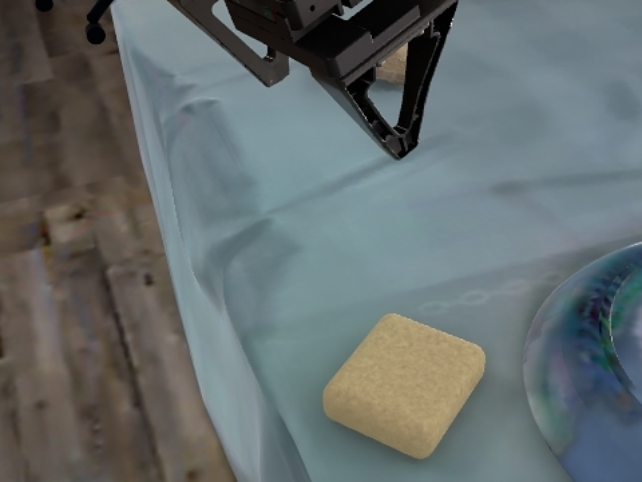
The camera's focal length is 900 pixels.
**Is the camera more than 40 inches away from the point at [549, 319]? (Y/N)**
N

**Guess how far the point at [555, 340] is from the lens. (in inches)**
19.5 inches, roughly.

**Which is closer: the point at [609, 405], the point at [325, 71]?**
The point at [325, 71] is in front.

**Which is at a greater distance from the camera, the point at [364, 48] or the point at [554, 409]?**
the point at [554, 409]

